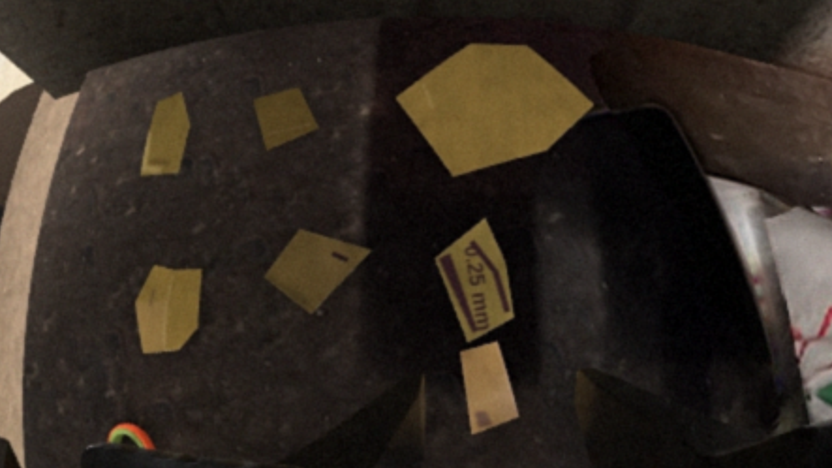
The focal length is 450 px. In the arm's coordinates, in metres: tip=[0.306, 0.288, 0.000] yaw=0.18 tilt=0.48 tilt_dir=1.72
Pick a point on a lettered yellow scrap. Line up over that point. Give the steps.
Lettered yellow scrap: pixel (483, 309)
Spot straight below the gripper: (485, 387)
Gap right in the image ≈ 0.000 m
Gap up in the image ≈ 0.029 m
Image right, in the arm's axes = (cos(yaw), sin(yaw)) = (cos(0.18), sin(0.18)) = (0.984, 0.179)
Image up, in the arm's axes = (-sin(yaw), cos(yaw)) = (-0.179, 0.984)
Move = gap right × image right + gap up × image up = 0.000 × (0.984, 0.179) + 0.029 × (-0.179, 0.984) = (-0.005, 0.029) m
New position = tip + move = (0.306, 0.288) + (-0.005, 0.029) = (0.301, 0.317) m
Length of the move = √((-0.005)² + 0.029²) = 0.029 m
Lined up to begin with (within 0.02 m)? 0.029 ≥ 0.02, so no
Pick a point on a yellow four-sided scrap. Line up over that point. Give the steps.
Yellow four-sided scrap: pixel (303, 267)
Spot straight below the gripper: (485, 387)
Gap right in the image ≈ -0.068 m
Gap up in the image ≈ 0.046 m
Image right, in the arm's axes = (cos(yaw), sin(yaw)) = (cos(0.18), sin(0.18)) = (0.984, 0.179)
Image up, in the arm's axes = (-sin(yaw), cos(yaw)) = (-0.179, 0.984)
Move = gap right × image right + gap up × image up = -0.068 × (0.984, 0.179) + 0.046 × (-0.179, 0.984) = (-0.075, 0.033) m
New position = tip + move = (0.306, 0.288) + (-0.075, 0.033) = (0.231, 0.321) m
Length of the move = √((-0.075)² + 0.033²) = 0.082 m
Lined up to begin with (within 0.02 m)? 0.082 ≥ 0.02, so no
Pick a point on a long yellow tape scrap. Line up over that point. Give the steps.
Long yellow tape scrap: pixel (169, 126)
Spot straight below the gripper: (485, 387)
Gap right in the image ≈ -0.147 m
Gap up in the image ≈ 0.120 m
Image right, in the arm's axes = (cos(yaw), sin(yaw)) = (cos(0.18), sin(0.18)) = (0.984, 0.179)
Image up, in the arm's axes = (-sin(yaw), cos(yaw)) = (-0.179, 0.984)
Move = gap right × image right + gap up × image up = -0.147 × (0.984, 0.179) + 0.120 × (-0.179, 0.984) = (-0.166, 0.092) m
New position = tip + move = (0.306, 0.288) + (-0.166, 0.092) = (0.140, 0.380) m
Length of the move = √((-0.166)² + 0.092²) = 0.190 m
Lined up to begin with (within 0.02 m)? 0.190 ≥ 0.02, so no
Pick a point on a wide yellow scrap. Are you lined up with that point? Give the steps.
Wide yellow scrap: pixel (489, 124)
Spot straight below the gripper: (485, 387)
Gap right in the image ≈ 0.006 m
Gap up in the image ≈ 0.106 m
Image right, in the arm's axes = (cos(yaw), sin(yaw)) = (cos(0.18), sin(0.18)) = (0.984, 0.179)
Image up, in the arm's axes = (-sin(yaw), cos(yaw)) = (-0.179, 0.984)
Move = gap right × image right + gap up × image up = 0.006 × (0.984, 0.179) + 0.106 × (-0.179, 0.984) = (-0.013, 0.105) m
New position = tip + move = (0.306, 0.288) + (-0.013, 0.105) = (0.293, 0.393) m
Length of the move = √((-0.013)² + 0.105²) = 0.106 m
Lined up (within 0.02 m)? 0.106 ≥ 0.02, so no
